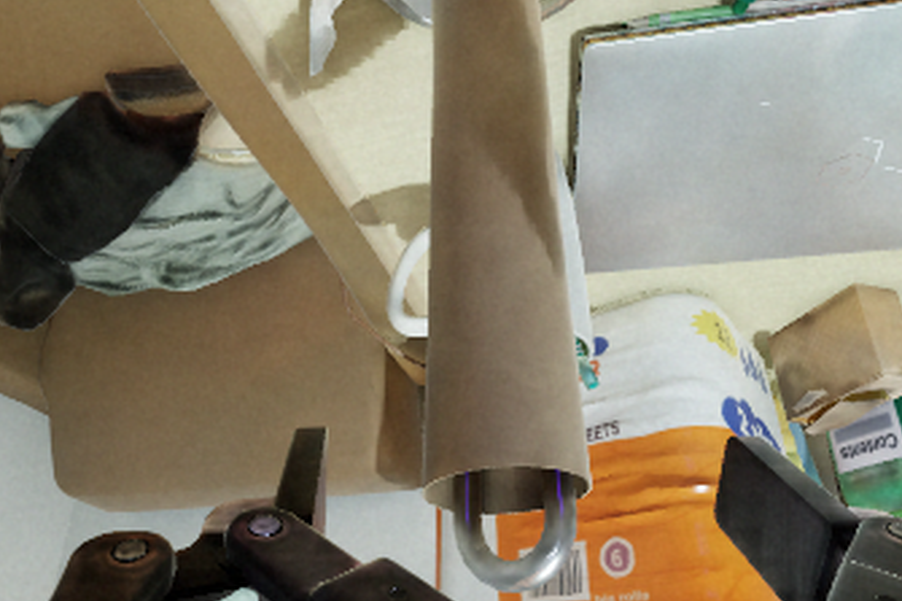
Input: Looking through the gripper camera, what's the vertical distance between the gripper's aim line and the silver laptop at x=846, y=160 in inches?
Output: Up 2 inches
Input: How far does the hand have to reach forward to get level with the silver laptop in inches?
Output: 12 inches
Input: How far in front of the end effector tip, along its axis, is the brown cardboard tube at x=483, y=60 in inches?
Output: 5 inches
